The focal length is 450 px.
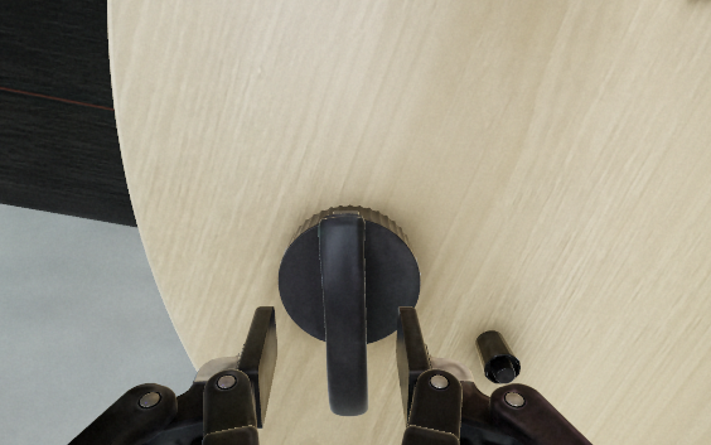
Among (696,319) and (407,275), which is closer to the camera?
(407,275)

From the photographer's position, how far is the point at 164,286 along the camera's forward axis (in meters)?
0.240

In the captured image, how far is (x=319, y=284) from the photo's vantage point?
0.705ft

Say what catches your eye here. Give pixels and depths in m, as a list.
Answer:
- black lid (369, 255): 0.209 m
- black marker cap (489, 342): 0.236 m

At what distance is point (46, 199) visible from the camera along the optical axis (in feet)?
3.105

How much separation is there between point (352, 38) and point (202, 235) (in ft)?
0.395

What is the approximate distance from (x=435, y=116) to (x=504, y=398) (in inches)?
5.18

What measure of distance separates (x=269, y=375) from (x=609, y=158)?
0.591 ft

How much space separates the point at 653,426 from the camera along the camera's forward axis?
0.267 m

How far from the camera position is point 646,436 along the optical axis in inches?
10.61

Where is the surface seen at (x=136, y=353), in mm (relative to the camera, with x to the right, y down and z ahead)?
(-286, 171, 588)

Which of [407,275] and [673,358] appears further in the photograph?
[673,358]

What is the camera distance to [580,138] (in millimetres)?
211

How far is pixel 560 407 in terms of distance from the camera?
263 mm

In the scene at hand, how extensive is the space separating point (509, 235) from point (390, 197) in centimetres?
6.3

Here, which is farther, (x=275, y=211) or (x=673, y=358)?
(x=673, y=358)

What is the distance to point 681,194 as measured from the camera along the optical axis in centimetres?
22.0

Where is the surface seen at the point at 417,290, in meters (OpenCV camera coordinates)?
(0.029, 0.032, 0.215)
